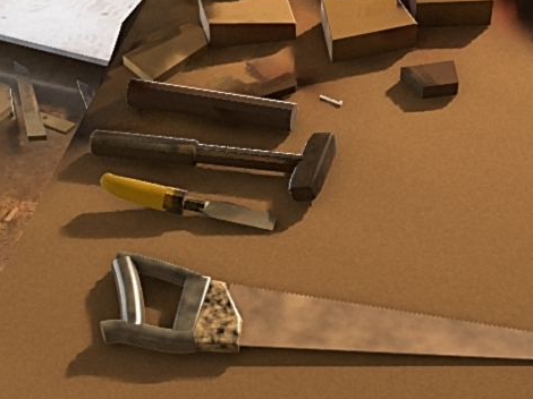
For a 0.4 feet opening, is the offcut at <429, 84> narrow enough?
Yes

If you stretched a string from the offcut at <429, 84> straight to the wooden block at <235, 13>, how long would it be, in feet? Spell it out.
One foot

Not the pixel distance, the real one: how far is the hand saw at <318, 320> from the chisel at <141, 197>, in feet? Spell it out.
One foot

